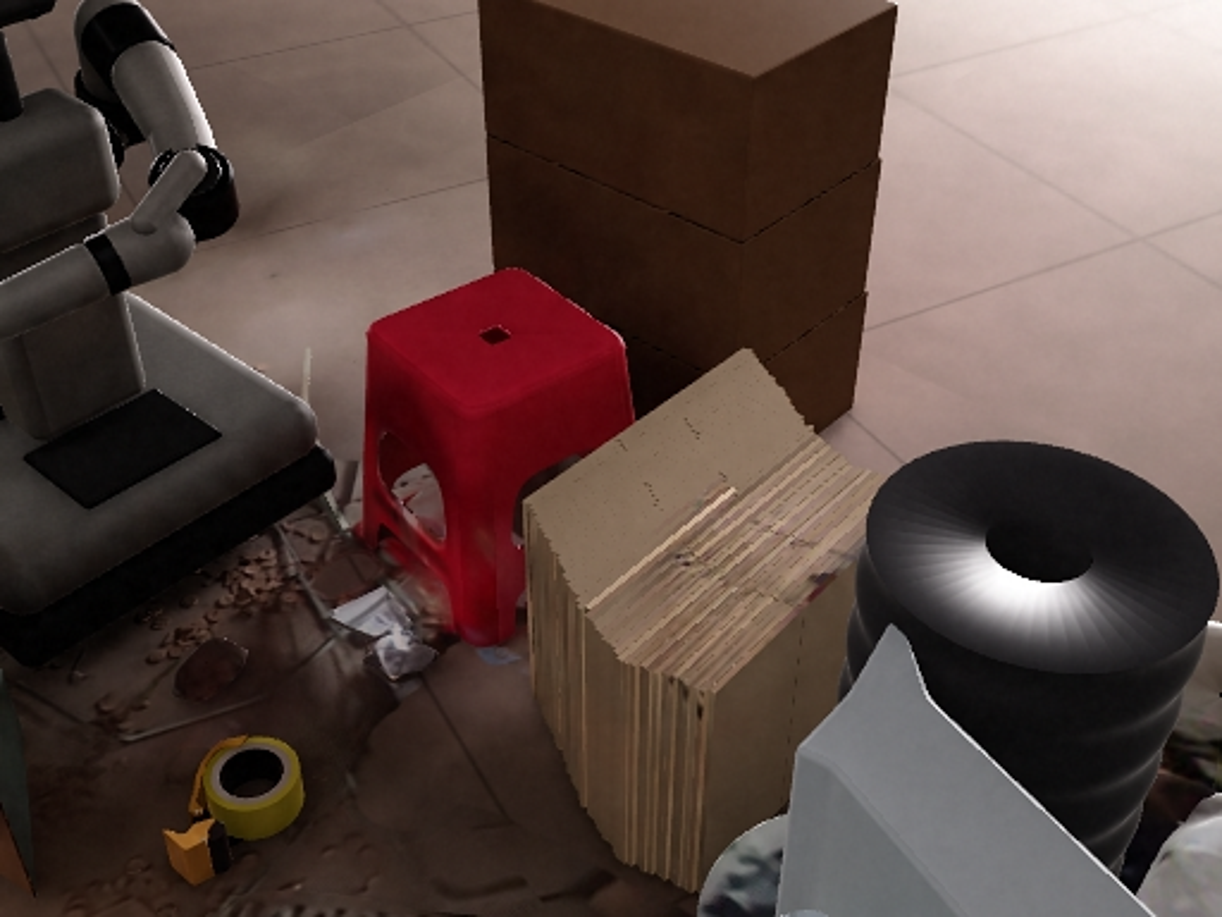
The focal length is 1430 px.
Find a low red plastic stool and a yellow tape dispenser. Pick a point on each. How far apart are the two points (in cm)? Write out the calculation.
Low red plastic stool: pixel (490, 395), depth ≈ 168.1 cm
Yellow tape dispenser: pixel (268, 813), depth ≈ 158.8 cm
Difference across the image ≈ 52.5 cm
Depth difference = 168.1 - 158.8 = 9.3 cm
Total distance = √(difference across the image² + depth difference²) = √(52.5² + 9.3²) = 53.3 cm
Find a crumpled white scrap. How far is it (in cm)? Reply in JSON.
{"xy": [378, 607], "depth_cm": 189.5}
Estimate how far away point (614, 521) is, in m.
1.55
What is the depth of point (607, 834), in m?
1.60
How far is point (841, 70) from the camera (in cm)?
178.3
